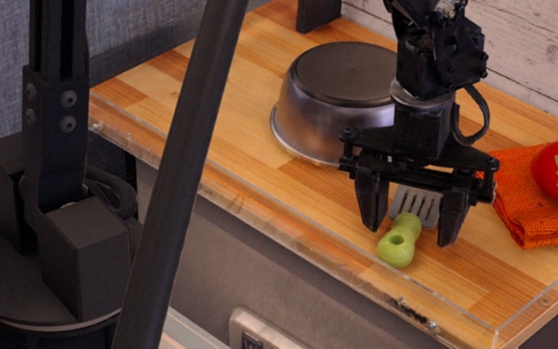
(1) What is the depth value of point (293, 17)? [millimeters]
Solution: 1106 mm.
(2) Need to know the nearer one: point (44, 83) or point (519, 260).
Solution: Point (44, 83).
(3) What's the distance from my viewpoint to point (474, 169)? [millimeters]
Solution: 799 mm.
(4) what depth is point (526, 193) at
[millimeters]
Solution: 893 mm.
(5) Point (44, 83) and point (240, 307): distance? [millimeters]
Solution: 397 mm.
